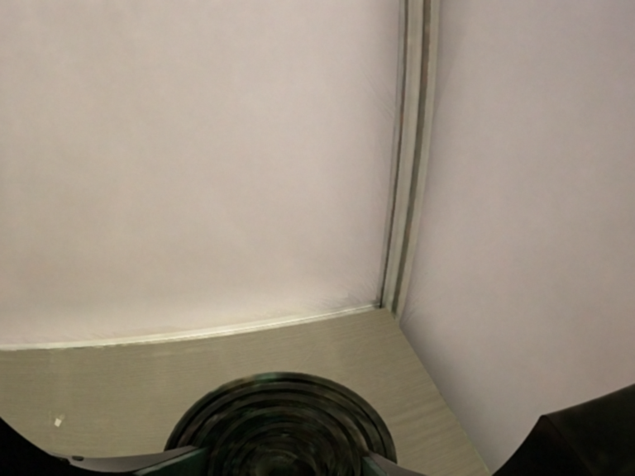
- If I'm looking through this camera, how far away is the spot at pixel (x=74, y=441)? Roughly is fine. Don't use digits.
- twenty-one centimetres
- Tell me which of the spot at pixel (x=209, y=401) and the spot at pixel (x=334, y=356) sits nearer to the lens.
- the spot at pixel (x=209, y=401)
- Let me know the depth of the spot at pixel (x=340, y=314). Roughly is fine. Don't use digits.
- forty-one centimetres
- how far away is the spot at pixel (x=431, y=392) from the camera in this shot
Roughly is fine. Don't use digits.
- twenty-eight centimetres
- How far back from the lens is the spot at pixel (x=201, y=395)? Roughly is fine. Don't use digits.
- twenty-eight centimetres
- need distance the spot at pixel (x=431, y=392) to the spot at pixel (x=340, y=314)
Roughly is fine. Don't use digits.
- sixteen centimetres
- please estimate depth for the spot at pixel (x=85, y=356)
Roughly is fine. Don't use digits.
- thirty-one centimetres
